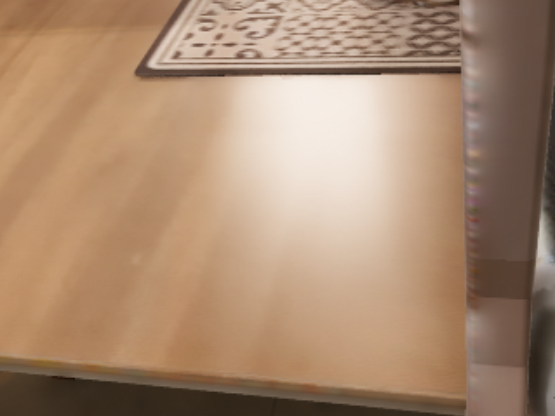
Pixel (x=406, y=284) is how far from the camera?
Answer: 462 millimetres
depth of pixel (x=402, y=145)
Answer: 562 millimetres
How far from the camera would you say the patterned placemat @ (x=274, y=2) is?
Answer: 749 millimetres
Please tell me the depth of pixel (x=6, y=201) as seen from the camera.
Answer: 559 millimetres
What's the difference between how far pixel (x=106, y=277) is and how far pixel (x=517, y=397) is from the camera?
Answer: 148 millimetres
